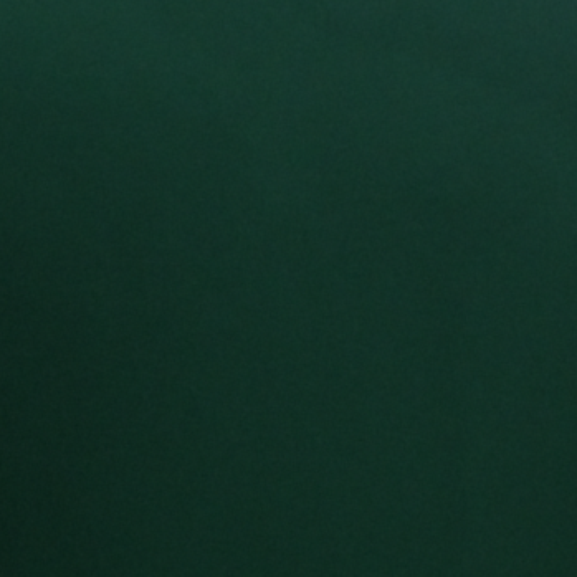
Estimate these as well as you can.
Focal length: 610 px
Along the camera's viewing axis, the spot at (x=500, y=20) is 1.1 inches out.
The spot at (x=253, y=253) is at a depth of 0.9 inches.
The distance between the camera and the spot at (x=156, y=5) comes out to 0.9 inches.
The spot at (x=250, y=242) has a depth from the camera of 0.9 inches.
Seen from the camera, the spot at (x=159, y=572) lies at a depth of 0.8 inches.
From the lens, the spot at (x=17, y=465) is about 0.7 inches away.
Taking depth into account, the spot at (x=17, y=465) and the spot at (x=156, y=5) are 0.7 inches apart.
